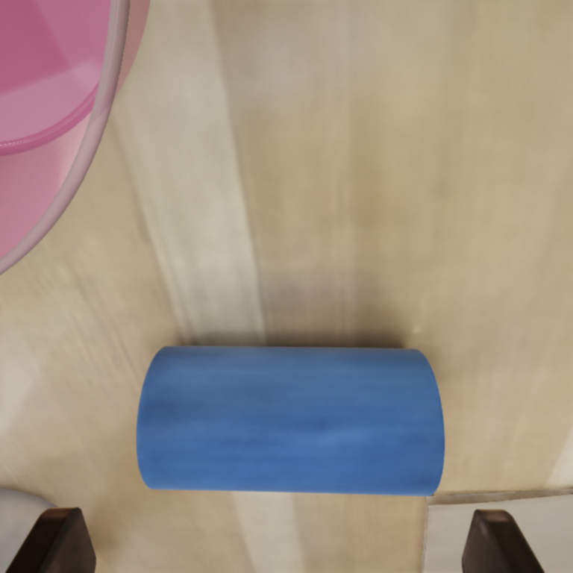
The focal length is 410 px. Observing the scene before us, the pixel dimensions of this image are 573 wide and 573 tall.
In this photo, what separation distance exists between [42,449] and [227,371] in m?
0.107

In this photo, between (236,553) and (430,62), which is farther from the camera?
(236,553)

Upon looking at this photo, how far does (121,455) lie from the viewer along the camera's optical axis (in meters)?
0.163

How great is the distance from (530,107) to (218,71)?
69 millimetres

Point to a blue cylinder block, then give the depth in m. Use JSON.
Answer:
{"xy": [370, 394], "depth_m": 0.102}

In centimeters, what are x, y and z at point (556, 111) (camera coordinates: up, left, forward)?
(3.9, -6.0, 9.0)

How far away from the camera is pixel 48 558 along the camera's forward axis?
7.7 centimetres

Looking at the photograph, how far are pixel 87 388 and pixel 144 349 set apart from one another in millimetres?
30

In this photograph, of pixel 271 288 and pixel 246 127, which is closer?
pixel 246 127

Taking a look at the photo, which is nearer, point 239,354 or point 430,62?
point 430,62

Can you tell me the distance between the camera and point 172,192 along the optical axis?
10.3 centimetres

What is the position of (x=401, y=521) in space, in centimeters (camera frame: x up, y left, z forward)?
(-10.7, -5.2, 18.6)

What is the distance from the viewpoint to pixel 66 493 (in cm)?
18.0

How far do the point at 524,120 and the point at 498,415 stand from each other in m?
0.101

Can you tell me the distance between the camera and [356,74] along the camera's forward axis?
0.087m

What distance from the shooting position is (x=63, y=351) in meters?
0.133

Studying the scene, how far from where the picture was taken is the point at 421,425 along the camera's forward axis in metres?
0.098

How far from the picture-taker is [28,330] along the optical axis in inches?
5.06
